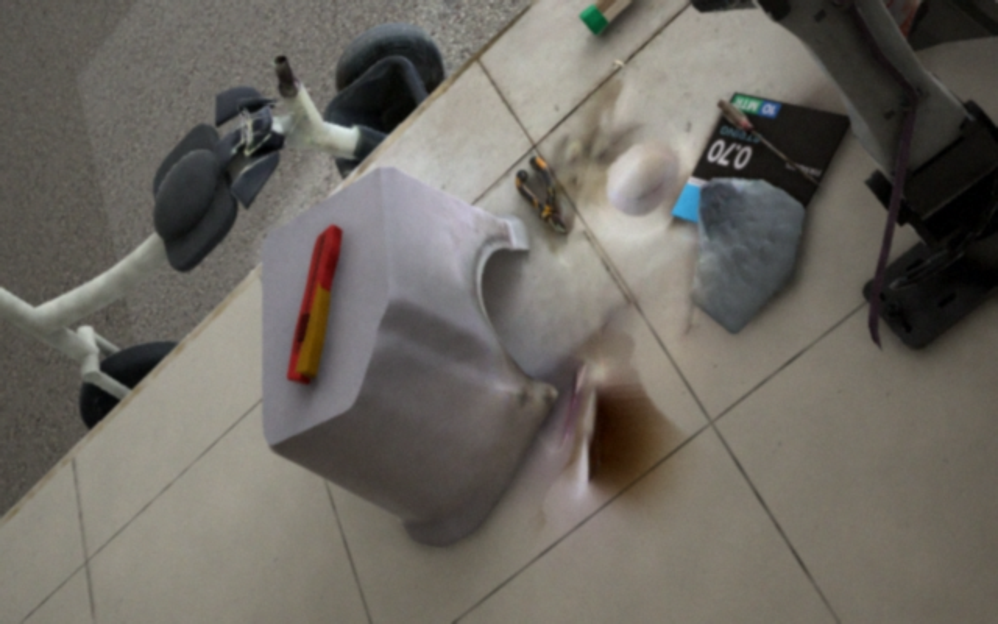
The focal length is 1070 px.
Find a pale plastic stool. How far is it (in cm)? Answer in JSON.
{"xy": [378, 425], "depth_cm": 91.4}
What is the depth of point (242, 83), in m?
2.262
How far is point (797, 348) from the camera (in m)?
0.888
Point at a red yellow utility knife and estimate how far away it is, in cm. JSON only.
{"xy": [309, 342], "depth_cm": 92.8}
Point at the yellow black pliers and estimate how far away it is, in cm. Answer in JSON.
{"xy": [548, 219], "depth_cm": 110.0}
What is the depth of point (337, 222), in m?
0.995
